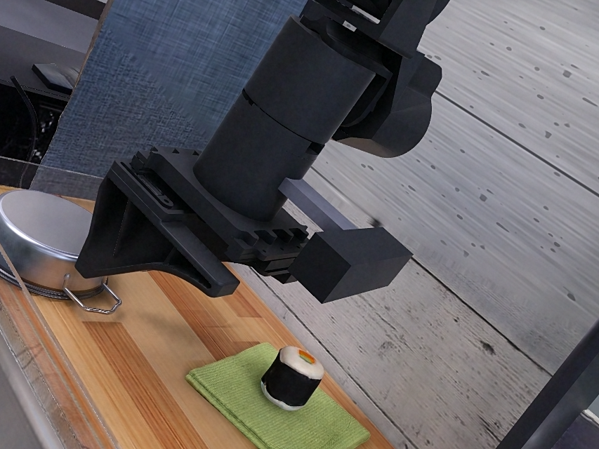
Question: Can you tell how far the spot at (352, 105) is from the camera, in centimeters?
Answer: 40.1

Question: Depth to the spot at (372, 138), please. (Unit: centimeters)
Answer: 43.4

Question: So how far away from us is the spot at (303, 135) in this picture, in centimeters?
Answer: 39.2

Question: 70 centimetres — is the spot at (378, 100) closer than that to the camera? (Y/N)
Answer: Y

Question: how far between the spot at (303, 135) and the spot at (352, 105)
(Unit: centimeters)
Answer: 3.3

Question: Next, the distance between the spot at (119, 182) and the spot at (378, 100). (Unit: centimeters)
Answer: 15.7

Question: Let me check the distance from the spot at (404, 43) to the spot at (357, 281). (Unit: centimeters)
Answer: 12.5

